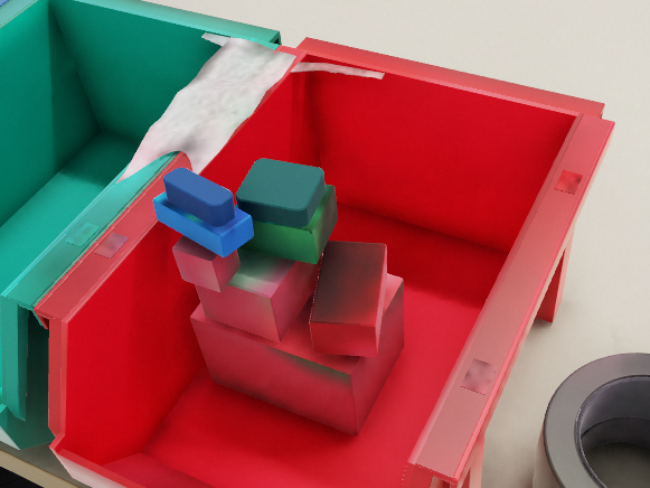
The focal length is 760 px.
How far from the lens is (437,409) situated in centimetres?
17.7

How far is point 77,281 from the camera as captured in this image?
21.6cm

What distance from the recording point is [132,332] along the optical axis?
0.767 ft

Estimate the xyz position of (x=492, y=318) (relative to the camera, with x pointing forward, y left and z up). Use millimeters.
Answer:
(194, -43, -19)

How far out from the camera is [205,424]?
10.29 inches

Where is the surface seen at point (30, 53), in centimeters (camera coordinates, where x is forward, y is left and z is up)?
(33.3, 12.3, 7.9)

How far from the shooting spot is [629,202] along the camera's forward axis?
0.322 metres

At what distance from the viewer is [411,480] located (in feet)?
0.554

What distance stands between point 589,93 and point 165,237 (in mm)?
237

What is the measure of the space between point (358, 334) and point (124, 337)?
71 millimetres

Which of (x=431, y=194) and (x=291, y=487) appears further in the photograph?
(x=431, y=194)

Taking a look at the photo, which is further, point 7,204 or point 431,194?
point 7,204

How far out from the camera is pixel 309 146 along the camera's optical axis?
30.8cm

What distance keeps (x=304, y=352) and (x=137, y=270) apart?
56 millimetres

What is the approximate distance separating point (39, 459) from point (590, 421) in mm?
184

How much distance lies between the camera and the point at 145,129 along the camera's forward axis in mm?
365
